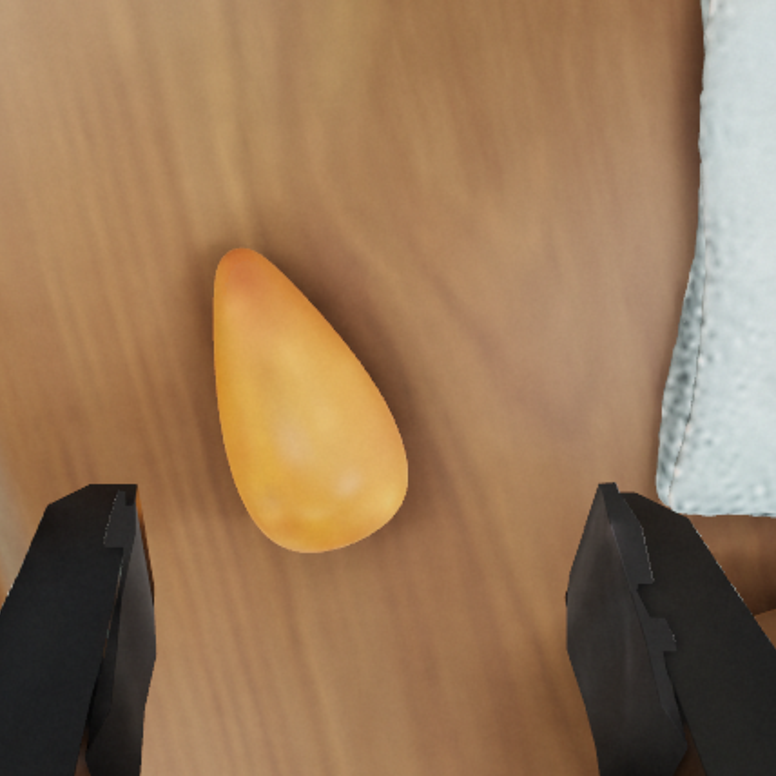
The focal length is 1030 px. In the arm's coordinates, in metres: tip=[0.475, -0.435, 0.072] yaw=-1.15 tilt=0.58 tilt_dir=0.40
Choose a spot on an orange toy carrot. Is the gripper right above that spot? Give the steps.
Orange toy carrot: pixel (330, 494)
Where the gripper would land: (340, 441)
Offset right in the image ≈ -0.002 m
Offset up in the image ≈ -0.009 m
Image right, in the arm's axes = (cos(yaw), sin(yaw)) = (cos(-1.15), sin(-1.15)) = (0.408, -0.913)
Image up, in the arm's axes = (-sin(yaw), cos(yaw)) = (0.913, 0.408)
Move = offset right · image right + offset up · image up = -0.002 · (0.408, -0.913) + (-0.009) · (0.913, 0.408) = (-0.009, -0.002) m
Goal = tip + move = (0.475, -0.435) + (-0.009, -0.002) = (0.466, -0.437) m
Distance to move = √((-0.009)² + (-0.002)²) = 0.009 m
Lined up (within 0.02 m)? 0.009 < 0.02, so yes
